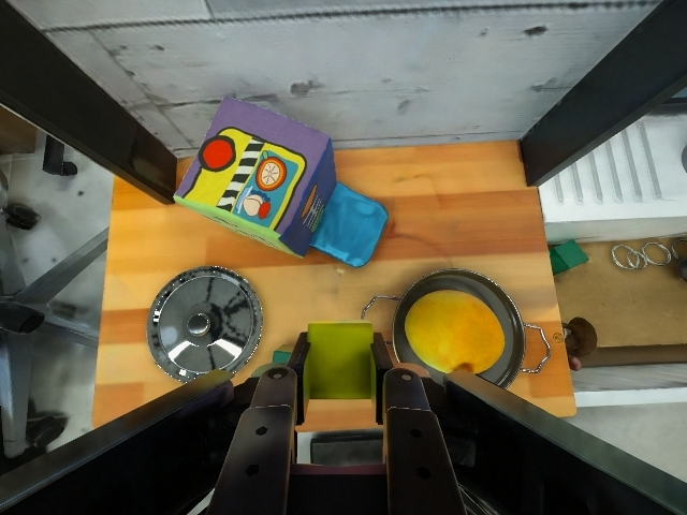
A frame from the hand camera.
1. What is the separation between the fingertips and the yellow round toy at (x=444, y=328)? Tell me briefly.
Around 0.08 m to the yellow round toy at (x=444, y=328).
2. How far to the left or right of where the gripper is pointing is the green block at (x=557, y=255)? Tell me briefly.
About 0.26 m to the right, I think.
3. Report the horizontal and vertical correction that brings the gripper in line with the colourful activity cube at (x=293, y=194). Tell me briefly.
Slide 0.03 m to the left and 0.08 m up.
4. find the forward offset of the colourful activity cube at (x=293, y=194) from the fingertips along the gripper's axis
Tell me briefly.
That'd be 0.04 m.
